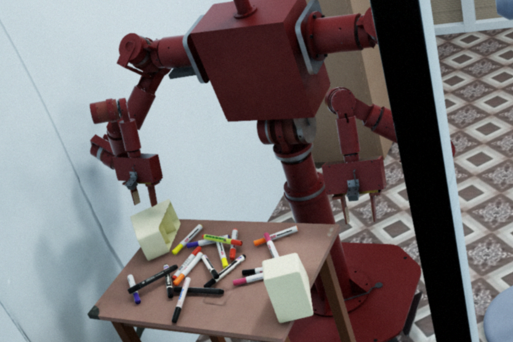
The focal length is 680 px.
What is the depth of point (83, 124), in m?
2.225
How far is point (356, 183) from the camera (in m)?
1.627
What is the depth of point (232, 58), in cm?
188.2
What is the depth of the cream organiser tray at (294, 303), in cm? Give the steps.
Physical size ≈ 16.2 cm
Edge pixels: (280, 256), (296, 319)
Apparent size = √((296 − 280)² + (319 − 256)²) = 65 px
Distance = focal length × physical size ÷ apparent size = 680 × 16.2 ÷ 65 = 169.5 cm
